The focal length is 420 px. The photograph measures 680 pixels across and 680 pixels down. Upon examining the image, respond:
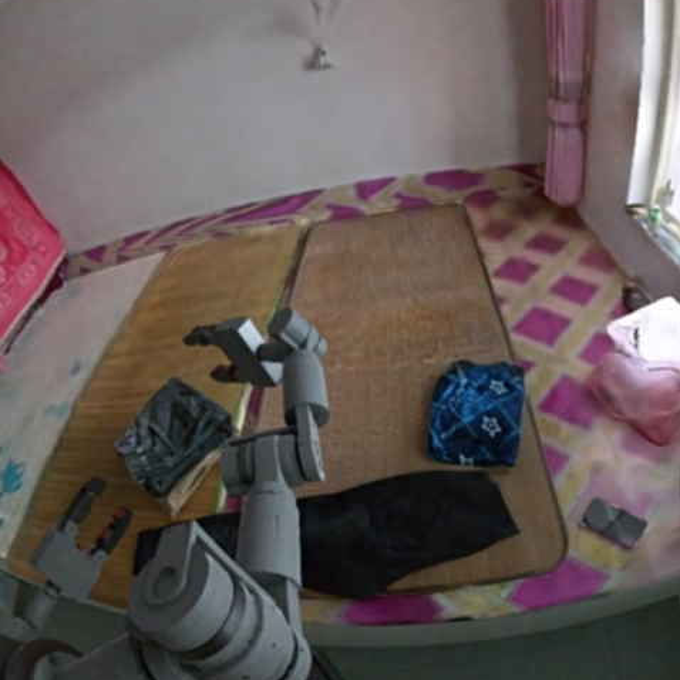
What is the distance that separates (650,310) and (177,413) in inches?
52.23

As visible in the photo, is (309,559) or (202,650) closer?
(202,650)

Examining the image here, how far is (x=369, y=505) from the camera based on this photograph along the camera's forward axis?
0.928m

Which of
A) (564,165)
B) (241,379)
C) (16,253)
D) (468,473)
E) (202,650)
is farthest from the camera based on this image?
(16,253)

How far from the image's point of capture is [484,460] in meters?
0.933

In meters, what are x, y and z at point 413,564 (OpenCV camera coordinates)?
(0.143, 0.483, 0.798)

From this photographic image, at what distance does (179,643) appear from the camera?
0.226m

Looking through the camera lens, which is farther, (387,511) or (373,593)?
(387,511)

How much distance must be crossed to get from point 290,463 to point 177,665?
1.078 ft

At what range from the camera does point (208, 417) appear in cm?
110.1

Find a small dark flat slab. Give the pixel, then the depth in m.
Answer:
(611, 518), 0.730 m

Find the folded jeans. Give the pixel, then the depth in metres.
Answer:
(165,417), 1.142 metres

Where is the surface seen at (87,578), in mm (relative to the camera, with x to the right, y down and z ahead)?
(-654, 573, 794)

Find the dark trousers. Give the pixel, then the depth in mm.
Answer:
(397, 517), 887 mm

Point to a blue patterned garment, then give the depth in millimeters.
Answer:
[473, 424], 980 millimeters

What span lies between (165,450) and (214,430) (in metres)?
0.154

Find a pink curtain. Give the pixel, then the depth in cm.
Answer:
(571,57), 114.2 cm

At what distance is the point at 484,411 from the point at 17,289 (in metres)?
2.536

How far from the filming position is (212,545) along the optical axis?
318 millimetres

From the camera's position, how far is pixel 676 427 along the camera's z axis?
0.784 metres

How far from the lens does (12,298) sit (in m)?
1.920

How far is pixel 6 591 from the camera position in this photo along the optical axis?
55.19 inches
